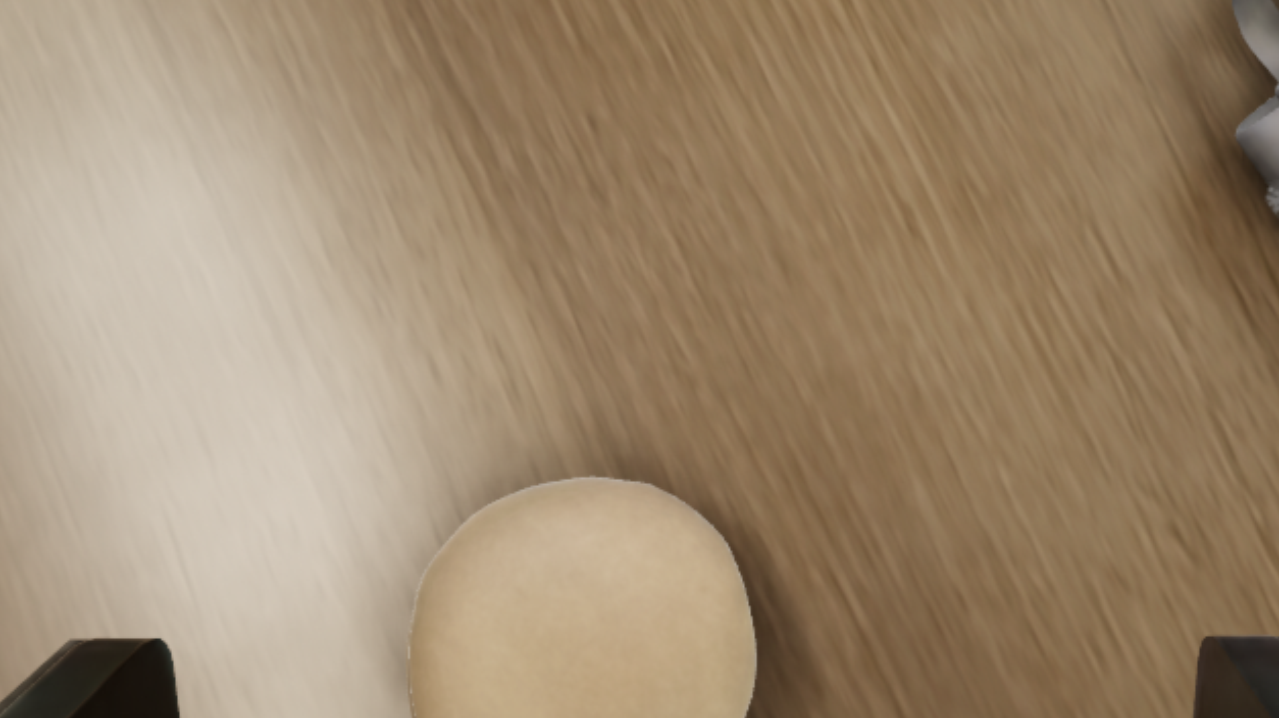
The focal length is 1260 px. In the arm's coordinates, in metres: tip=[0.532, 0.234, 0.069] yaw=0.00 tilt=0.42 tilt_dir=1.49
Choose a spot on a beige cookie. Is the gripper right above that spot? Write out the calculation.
Beige cookie: pixel (635, 653)
Where the gripper would land: (703, 614)
Error right in the image ≈ -0.009 m
Error up in the image ≈ -0.005 m
Image right, in the arm's axes = (cos(yaw), sin(yaw)) = (cos(0.00), sin(0.00)) = (1.000, 0.000)
Image up, in the arm's axes = (-sin(yaw), cos(yaw)) = (0.000, 1.000)
Move = error right × image right + error up × image up = -0.009 × (1.000, 0.000) + (-0.005) × (0.000, 1.000) = (-0.009, -0.005) m
New position = tip + move = (0.532, 0.234) + (-0.009, -0.005) = (0.523, 0.229) m
Length of the move = √((-0.009)² + (-0.005)²) = 0.010 m
Lined up (within 0.02 m)? 0.010 < 0.02, so yes
